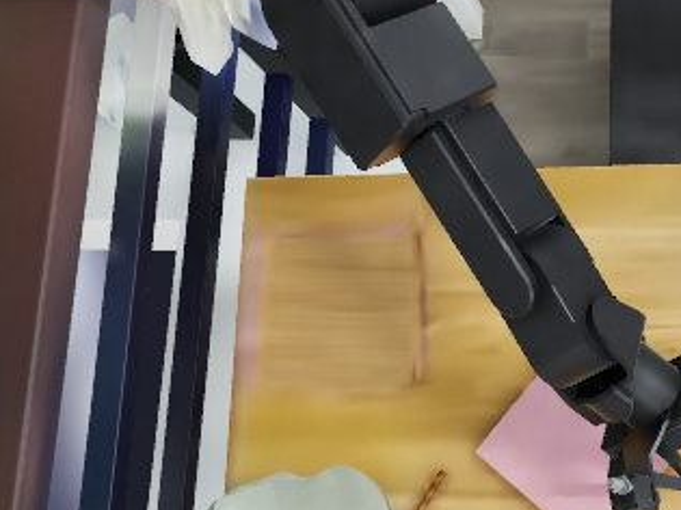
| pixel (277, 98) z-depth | 1.7 m |
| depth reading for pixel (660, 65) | 1.7 m |
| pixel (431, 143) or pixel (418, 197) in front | pixel (431, 143) |
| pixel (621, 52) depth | 1.7 m |
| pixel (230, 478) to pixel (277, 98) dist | 0.6 m |
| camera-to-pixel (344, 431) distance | 1.2 m |
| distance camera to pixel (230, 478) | 1.2 m |
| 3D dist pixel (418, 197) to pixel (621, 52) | 0.6 m |
